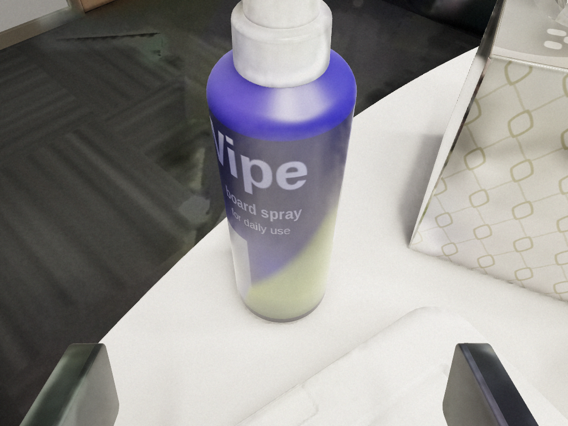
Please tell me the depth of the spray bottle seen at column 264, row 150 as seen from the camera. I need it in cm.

13.7

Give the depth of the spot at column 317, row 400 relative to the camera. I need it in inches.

6.5

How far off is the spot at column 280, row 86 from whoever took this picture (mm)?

130

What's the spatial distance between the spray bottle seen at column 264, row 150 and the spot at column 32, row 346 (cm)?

104.5

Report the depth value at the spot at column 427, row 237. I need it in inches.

9.9

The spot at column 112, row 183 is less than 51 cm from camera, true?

no

